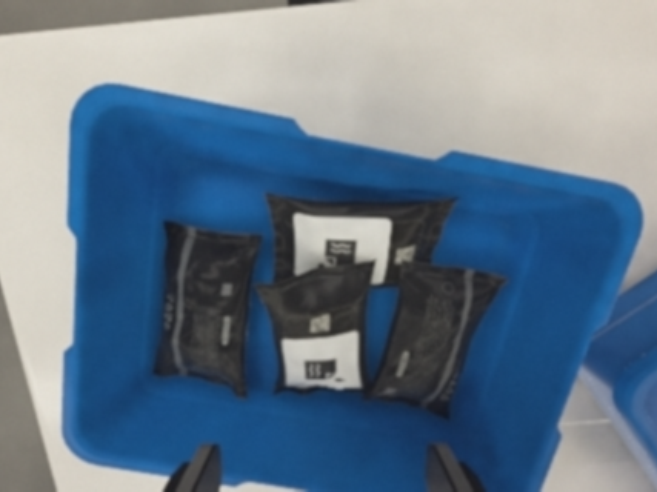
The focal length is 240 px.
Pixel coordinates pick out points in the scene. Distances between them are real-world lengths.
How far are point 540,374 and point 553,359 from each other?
0.015m

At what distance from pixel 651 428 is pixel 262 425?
0.880 ft

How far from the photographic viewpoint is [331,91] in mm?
193

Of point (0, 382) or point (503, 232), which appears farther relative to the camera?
point (0, 382)

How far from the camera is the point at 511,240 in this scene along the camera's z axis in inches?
8.07

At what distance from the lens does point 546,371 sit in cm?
16.8

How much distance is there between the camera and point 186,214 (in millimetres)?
199

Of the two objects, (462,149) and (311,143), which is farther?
(462,149)

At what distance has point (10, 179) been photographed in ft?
0.638

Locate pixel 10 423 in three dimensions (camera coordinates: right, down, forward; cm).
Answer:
(-151.4, 84.1, 108.1)

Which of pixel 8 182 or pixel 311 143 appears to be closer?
pixel 311 143

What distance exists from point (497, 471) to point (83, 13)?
168.3cm

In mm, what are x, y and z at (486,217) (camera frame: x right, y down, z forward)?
(133, -24, 206)

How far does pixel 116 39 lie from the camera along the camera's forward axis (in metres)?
0.182

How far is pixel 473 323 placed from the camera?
7.67 inches

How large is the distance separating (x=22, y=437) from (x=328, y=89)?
2.009 metres

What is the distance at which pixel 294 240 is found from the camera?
18.1cm
